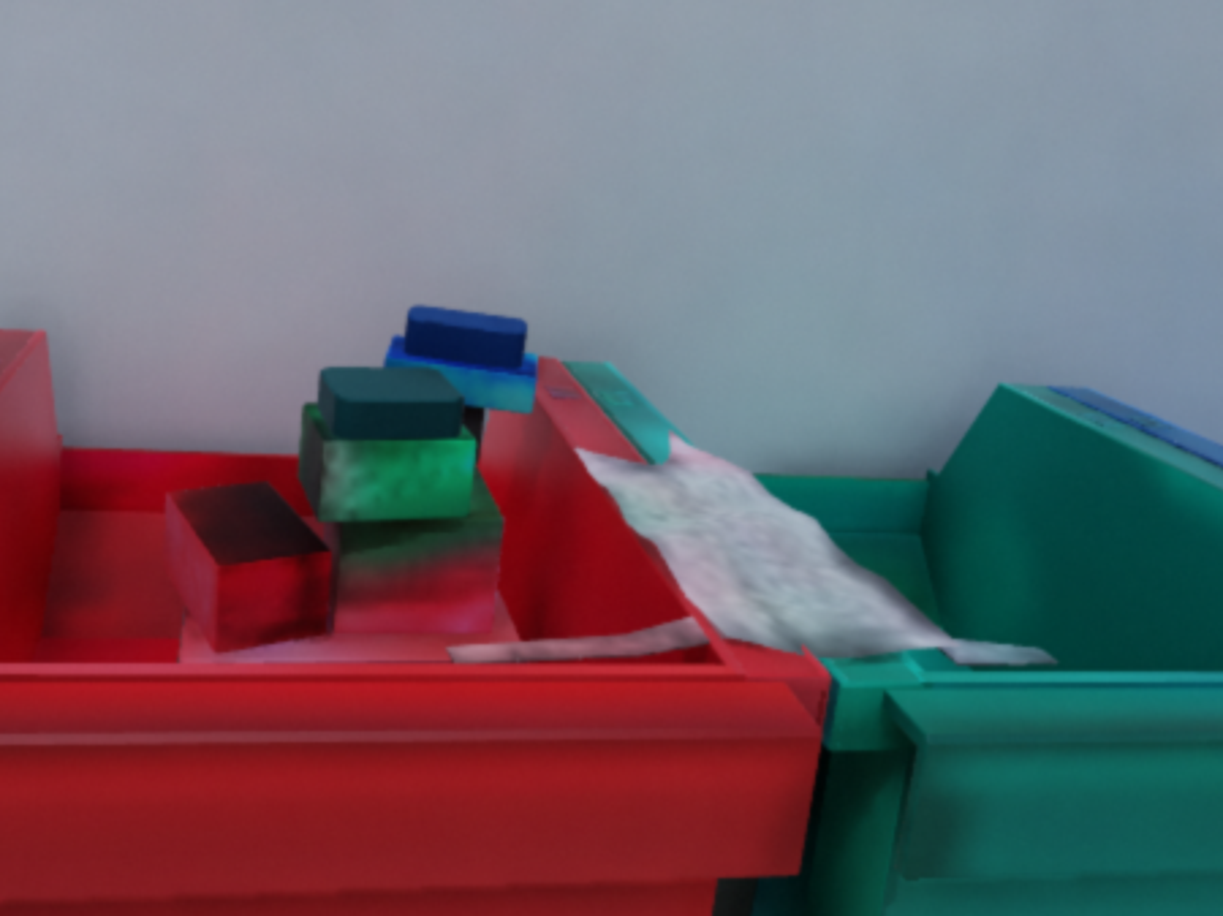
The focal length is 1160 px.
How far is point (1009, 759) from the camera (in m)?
0.127
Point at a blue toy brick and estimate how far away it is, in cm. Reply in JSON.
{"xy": [506, 376], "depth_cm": 21.1}
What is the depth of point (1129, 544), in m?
0.240
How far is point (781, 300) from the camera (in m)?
0.302
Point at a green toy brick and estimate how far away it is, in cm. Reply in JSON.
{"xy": [425, 455], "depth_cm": 19.1}
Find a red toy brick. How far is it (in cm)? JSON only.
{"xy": [232, 536], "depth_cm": 19.5}
